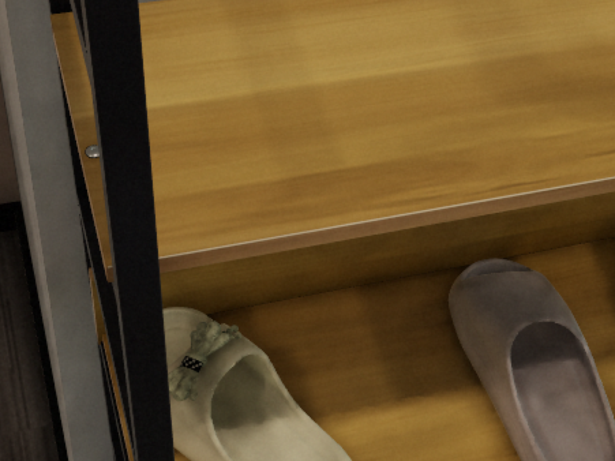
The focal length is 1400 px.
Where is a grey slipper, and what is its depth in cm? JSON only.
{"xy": [576, 433], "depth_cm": 120.8}
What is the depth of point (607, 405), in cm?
121.4
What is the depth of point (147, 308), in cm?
83.2
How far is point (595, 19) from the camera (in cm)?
103.3
